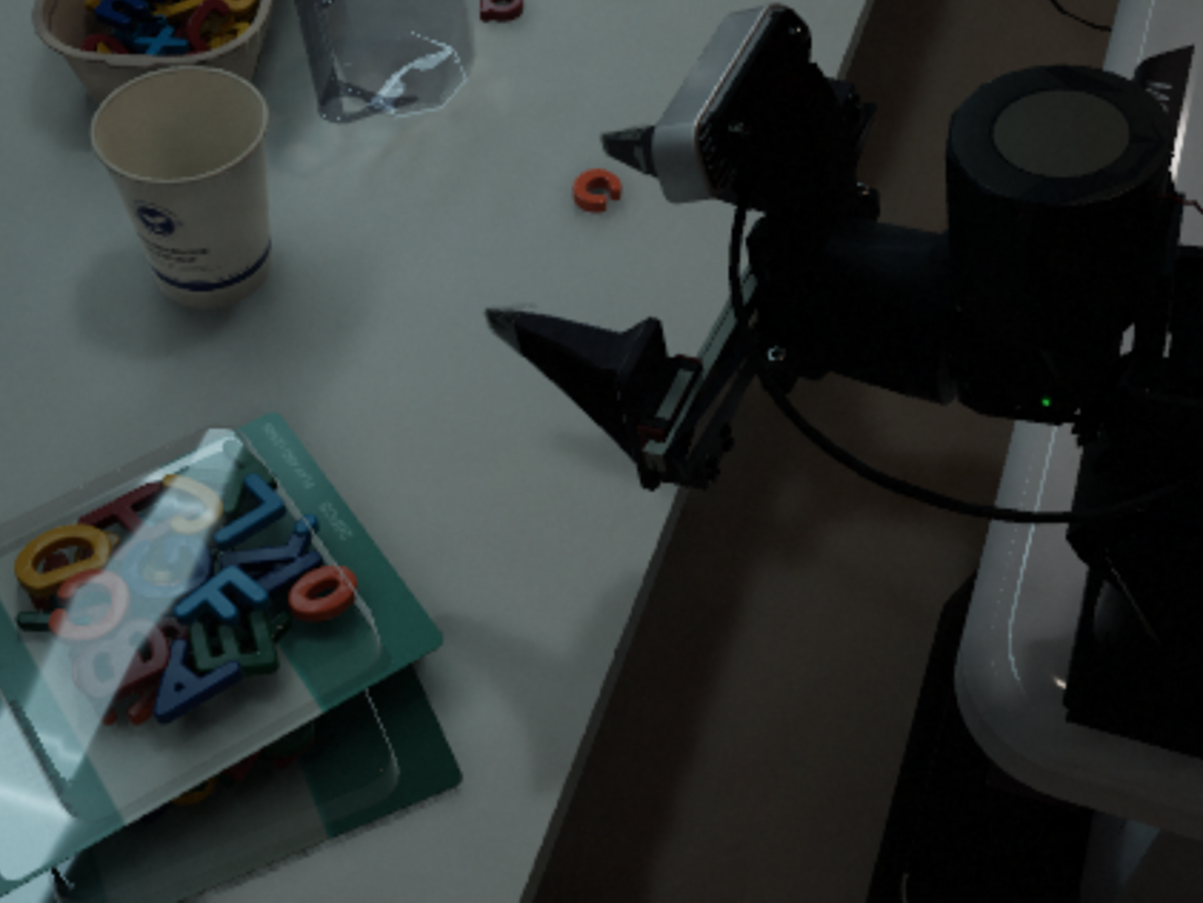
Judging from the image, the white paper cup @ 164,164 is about 104 mm long.
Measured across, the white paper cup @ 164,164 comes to 64 mm.
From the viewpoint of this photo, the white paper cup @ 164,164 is 782 mm away.
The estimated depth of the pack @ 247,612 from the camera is 629 mm.
